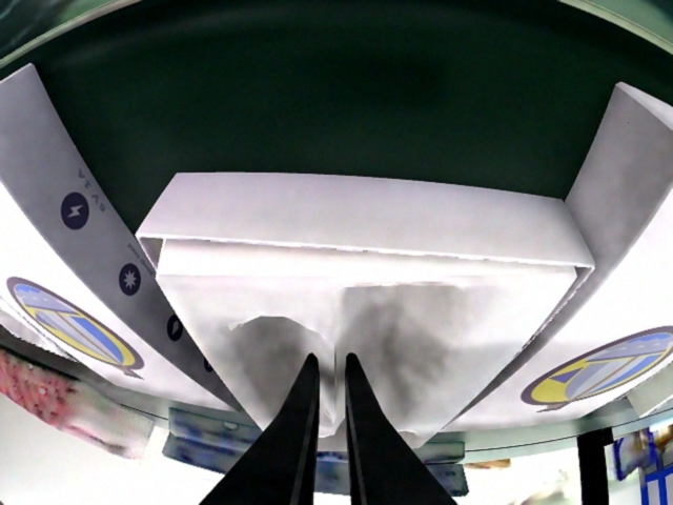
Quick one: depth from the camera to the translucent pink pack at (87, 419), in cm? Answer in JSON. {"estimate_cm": 49.1}
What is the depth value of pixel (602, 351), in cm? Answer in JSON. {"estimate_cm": 8.3}
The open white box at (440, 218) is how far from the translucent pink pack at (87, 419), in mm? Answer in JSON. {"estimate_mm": 784}
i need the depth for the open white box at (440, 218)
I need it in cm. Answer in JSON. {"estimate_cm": 6.7}
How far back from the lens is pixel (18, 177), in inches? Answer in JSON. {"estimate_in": 2.1}
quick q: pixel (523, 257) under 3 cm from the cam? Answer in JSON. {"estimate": false}
